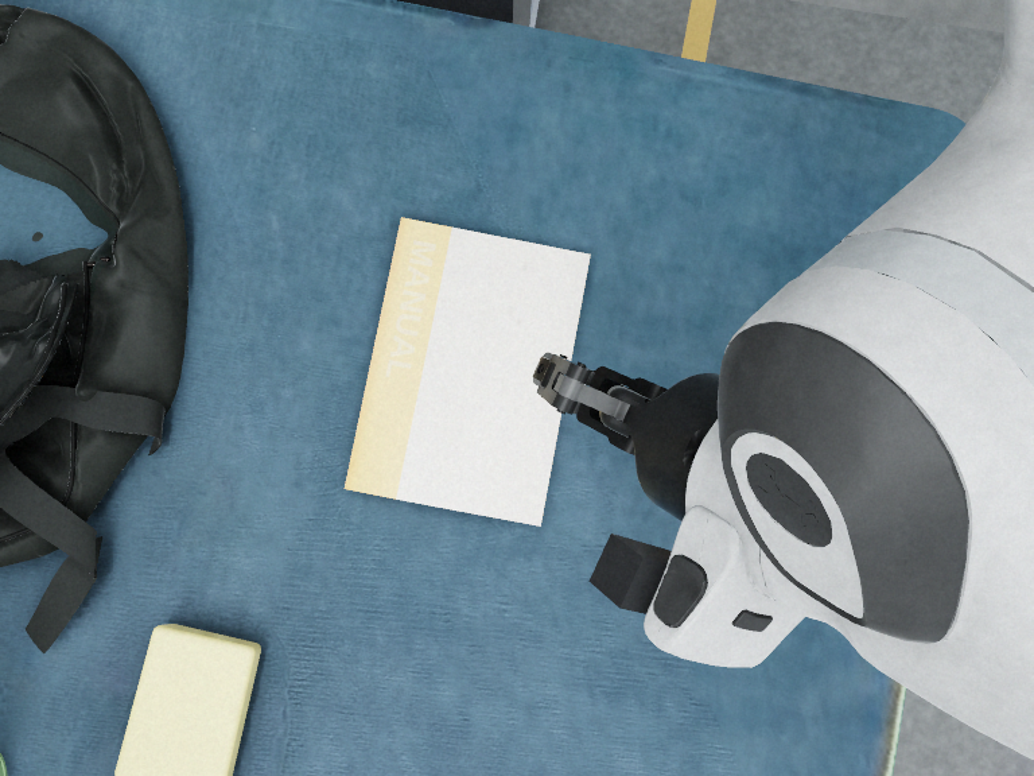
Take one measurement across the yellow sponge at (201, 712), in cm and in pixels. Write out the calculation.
Actual span ≈ 7.6 cm
Endpoints: (134, 697), (244, 722)
Span in pixels = √((244 - 134)² + (722 - 697)²) = 113 px
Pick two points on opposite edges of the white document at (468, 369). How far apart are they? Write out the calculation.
Actual span ≈ 20.8 cm
Endpoints: (442, 507), (495, 235)
Span in pixels = √((495 - 442)² + (507 - 235)²) = 277 px
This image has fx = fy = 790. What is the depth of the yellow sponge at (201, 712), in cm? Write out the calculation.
Distance = focal length · actual span / span in pixels = 790 · 7.6 / 113 = 53.1 cm
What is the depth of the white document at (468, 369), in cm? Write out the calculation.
Distance = focal length · actual span / span in pixels = 790 · 20.8 / 277 = 59.3 cm
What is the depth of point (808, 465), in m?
0.212
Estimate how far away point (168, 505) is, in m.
0.581
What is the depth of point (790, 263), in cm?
61.1
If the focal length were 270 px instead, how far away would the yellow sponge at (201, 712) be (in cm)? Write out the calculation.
Distance = focal length · actual span / span in pixels = 270 · 7.6 / 113 = 18.2 cm
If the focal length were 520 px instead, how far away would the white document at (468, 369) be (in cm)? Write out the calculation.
Distance = focal length · actual span / span in pixels = 520 · 20.8 / 277 = 39.0 cm
